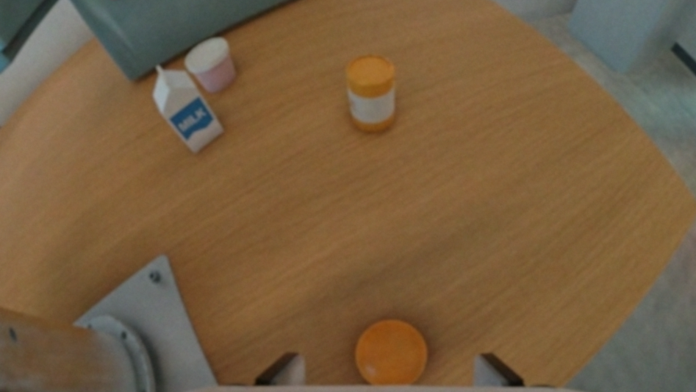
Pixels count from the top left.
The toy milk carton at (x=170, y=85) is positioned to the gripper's left.
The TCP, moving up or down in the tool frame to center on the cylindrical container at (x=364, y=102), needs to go 8 in up.
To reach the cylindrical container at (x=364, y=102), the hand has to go left.
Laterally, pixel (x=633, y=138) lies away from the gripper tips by 12 in right.
